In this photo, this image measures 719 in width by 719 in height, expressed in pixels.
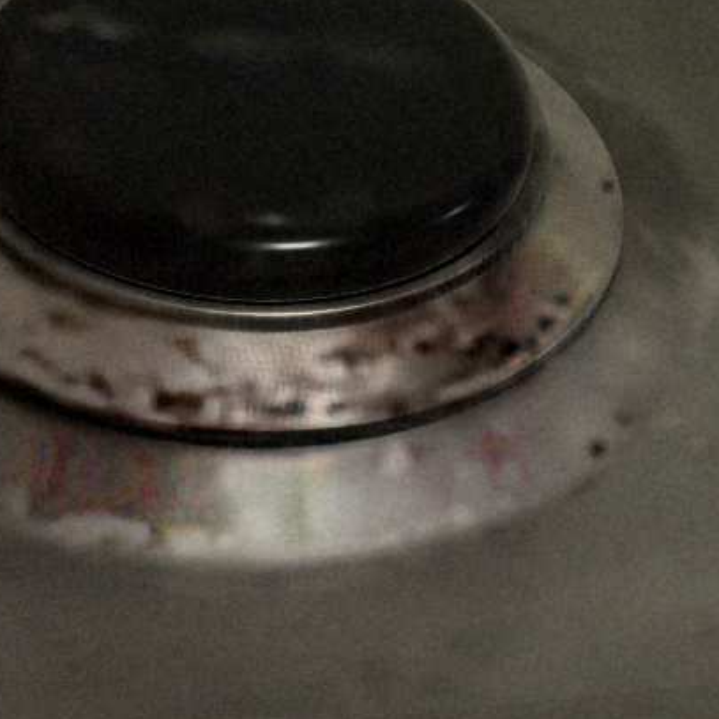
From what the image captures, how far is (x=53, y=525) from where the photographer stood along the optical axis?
33.1 cm

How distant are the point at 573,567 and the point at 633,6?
0.127 metres

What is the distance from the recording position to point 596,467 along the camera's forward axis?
34.6cm

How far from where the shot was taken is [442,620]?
32.4 cm

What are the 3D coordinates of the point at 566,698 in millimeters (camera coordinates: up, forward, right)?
(-40, 316, 24)

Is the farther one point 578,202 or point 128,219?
point 578,202

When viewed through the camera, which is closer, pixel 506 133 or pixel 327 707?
pixel 327 707

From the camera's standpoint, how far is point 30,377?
13.19 inches

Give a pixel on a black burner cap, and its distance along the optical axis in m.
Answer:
(221,182), 0.337 m

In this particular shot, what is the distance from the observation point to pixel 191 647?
0.318 m

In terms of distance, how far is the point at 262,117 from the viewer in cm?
34.7

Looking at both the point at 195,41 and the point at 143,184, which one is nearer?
the point at 143,184

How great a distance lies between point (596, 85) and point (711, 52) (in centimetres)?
2.2

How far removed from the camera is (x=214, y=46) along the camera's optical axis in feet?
1.174

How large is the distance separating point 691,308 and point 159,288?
79 mm

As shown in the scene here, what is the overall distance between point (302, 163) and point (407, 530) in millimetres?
48

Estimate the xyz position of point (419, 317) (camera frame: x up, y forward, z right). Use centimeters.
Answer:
(0.5, 34.0, 0.8)

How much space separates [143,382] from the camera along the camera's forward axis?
1.091 ft
